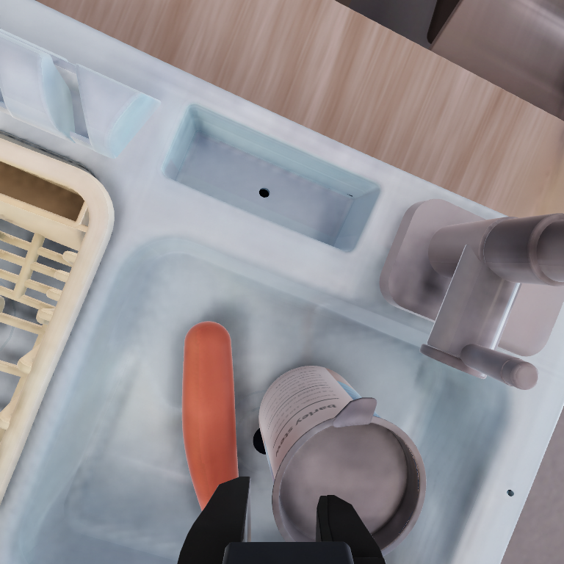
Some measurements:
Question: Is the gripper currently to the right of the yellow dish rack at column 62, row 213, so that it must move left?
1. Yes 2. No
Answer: 1

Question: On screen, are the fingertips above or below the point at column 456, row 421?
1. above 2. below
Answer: 2

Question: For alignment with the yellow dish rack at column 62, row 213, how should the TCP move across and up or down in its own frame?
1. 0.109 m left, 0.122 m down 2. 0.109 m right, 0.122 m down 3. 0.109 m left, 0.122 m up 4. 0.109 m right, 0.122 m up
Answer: 3

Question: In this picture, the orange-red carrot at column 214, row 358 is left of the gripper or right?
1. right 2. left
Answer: 2

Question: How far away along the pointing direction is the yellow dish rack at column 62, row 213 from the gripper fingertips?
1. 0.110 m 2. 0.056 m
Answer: 2

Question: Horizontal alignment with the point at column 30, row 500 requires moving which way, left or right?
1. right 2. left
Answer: 2

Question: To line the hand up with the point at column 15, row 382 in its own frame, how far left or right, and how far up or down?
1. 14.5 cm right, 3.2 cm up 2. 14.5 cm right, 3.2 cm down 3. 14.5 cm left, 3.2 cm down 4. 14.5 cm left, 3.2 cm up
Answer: 4

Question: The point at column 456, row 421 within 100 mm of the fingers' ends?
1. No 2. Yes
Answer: 1

